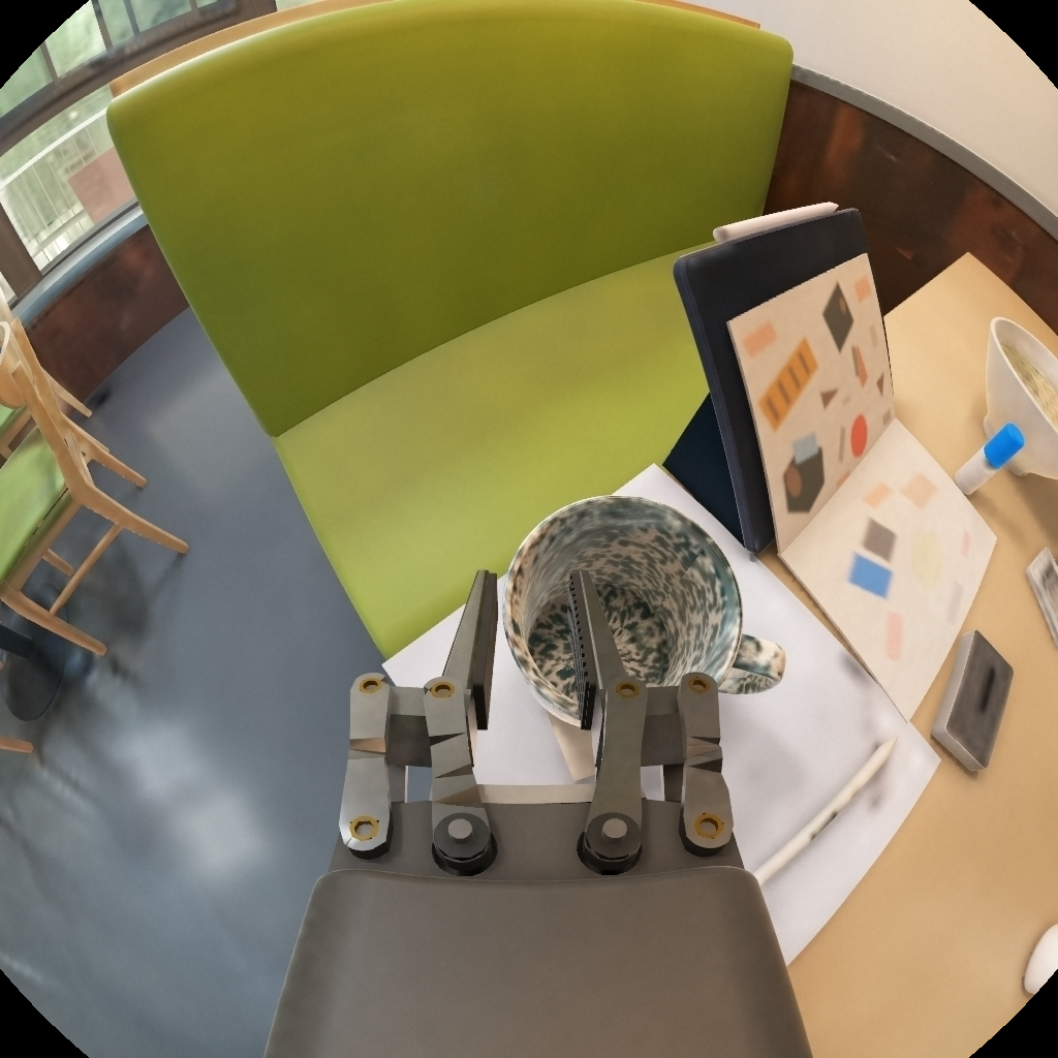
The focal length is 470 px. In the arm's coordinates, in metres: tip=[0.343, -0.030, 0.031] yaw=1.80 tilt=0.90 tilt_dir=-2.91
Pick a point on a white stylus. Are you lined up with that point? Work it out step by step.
White stylus: pixel (786, 217)
Going straight down, the gripper lands at: (532, 637)
Offset right in the image ≈ 0.157 m
Offset up in the image ≈ 0.206 m
Image right, in the arm's axes = (cos(yaw), sin(yaw)) = (cos(1.80), sin(1.80)) = (-0.227, 0.974)
Image up, in the arm's axes = (-sin(yaw), cos(yaw)) = (-0.974, -0.227)
Move = offset right × image right + offset up × image up = 0.157 × (-0.227, 0.974) + 0.206 × (-0.974, -0.227) = (-0.236, 0.106) m
New position = tip + move = (0.343, -0.030) + (-0.236, 0.106) = (0.107, 0.076) m
Length of the move = √((-0.236)² + 0.106²) = 0.259 m
Lined up (within 0.02 m)? 0.259 ≥ 0.02, so no
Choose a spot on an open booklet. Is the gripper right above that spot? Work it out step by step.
Open booklet: pixel (850, 498)
Going straight down, the gripper lands at: (532, 637)
Offset right in the image ≈ 0.232 m
Offset up in the image ≈ 0.091 m
Image right, in the arm's axes = (cos(yaw), sin(yaw)) = (cos(1.80), sin(1.80)) = (-0.227, 0.974)
Image up, in the arm's axes = (-sin(yaw), cos(yaw)) = (-0.974, -0.227)
Move = offset right × image right + offset up × image up = 0.232 × (-0.227, 0.974) + 0.091 × (-0.974, -0.227) = (-0.141, 0.205) m
New position = tip + move = (0.343, -0.030) + (-0.141, 0.205) = (0.202, 0.175) m
Length of the move = √((-0.141)² + 0.205²) = 0.249 m
Lined up (within 0.02 m)? 0.249 ≥ 0.02, so no
